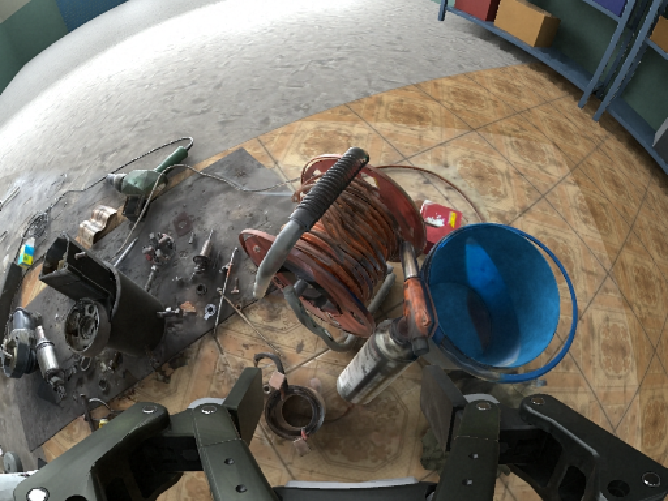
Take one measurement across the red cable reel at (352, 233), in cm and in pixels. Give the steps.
Actual span ≈ 20.9 cm
Edges: (288, 302), (399, 185)
Span in pixels = √((399 - 288)² + (302 - 185)²) = 161 px
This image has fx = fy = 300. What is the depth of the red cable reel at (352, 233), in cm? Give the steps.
Distance from the camera = focal length × actual span / span in pixels = 300 × 20.9 / 161 = 38.9 cm
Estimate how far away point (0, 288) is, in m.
0.48
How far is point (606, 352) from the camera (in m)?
0.47
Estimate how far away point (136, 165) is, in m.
0.75
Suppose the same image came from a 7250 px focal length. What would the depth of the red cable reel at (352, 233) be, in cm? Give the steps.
Distance from the camera = focal length × actual span / span in pixels = 7250 × 20.9 / 161 = 941.1 cm
